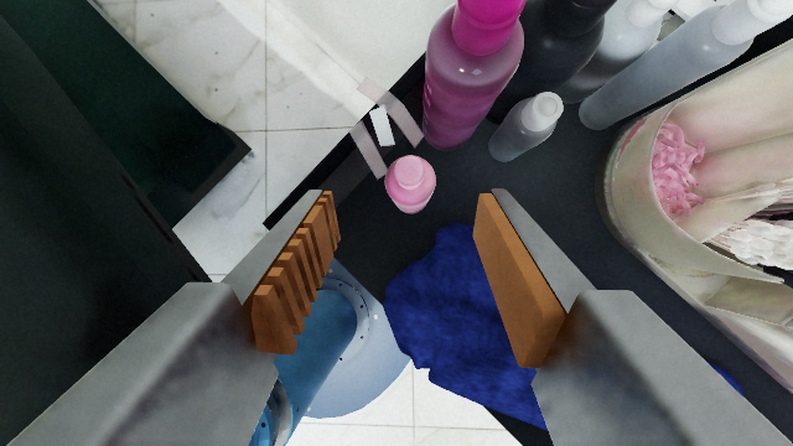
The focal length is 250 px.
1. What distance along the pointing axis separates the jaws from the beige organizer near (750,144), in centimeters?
It's 12.3 centimeters.
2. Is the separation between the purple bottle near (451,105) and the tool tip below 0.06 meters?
no
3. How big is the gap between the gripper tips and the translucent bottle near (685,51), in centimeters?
That's about 20.9 centimeters.
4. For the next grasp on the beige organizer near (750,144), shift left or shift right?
Right, no doubt.
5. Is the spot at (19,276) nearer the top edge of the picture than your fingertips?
No.
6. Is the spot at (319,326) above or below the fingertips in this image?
The spot at (319,326) appears below the fingertips in the image.
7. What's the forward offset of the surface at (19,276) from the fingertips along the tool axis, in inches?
3.9 inches along the approach axis.
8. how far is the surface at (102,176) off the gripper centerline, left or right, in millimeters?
Looks like 384 millimeters to the left.
